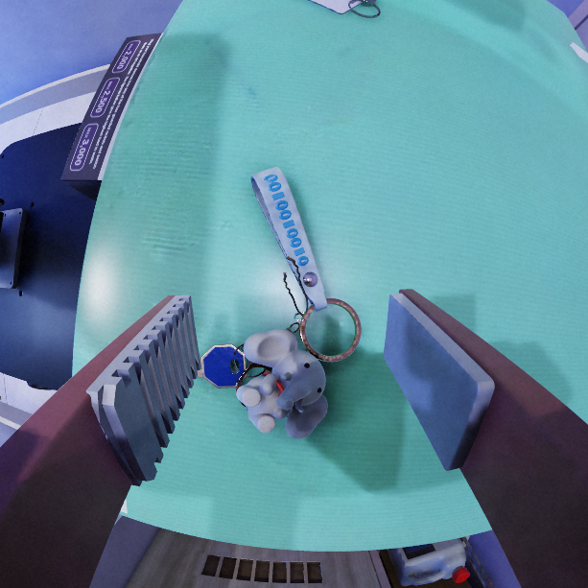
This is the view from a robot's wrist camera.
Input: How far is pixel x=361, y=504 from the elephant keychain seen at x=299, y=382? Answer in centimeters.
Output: 9.8 cm
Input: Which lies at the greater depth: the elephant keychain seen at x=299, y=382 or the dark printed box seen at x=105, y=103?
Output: The dark printed box
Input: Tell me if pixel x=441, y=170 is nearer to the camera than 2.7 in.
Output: No
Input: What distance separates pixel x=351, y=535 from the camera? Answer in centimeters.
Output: 14.7 cm
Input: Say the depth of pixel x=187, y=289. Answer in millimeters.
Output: 157 mm
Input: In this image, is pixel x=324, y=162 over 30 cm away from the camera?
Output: No
